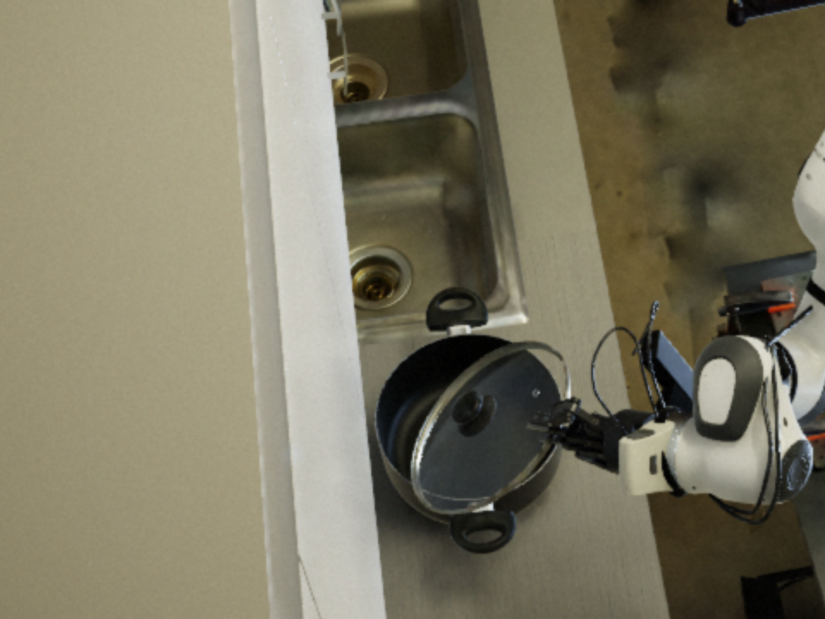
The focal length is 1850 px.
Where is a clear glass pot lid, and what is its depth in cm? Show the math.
Location: (442, 456)
Edges: (419, 499), (561, 357)
Span in pixels = sqrt((561 - 419)**2 + (499 - 357)**2) = 201 px
True span ~ 24.6 cm
Depth = focal length * true span / span in pixels = 1850 * 24.6 / 201 = 226.4 cm
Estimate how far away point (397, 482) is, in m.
2.379
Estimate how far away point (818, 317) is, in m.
2.037
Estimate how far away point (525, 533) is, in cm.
241.6
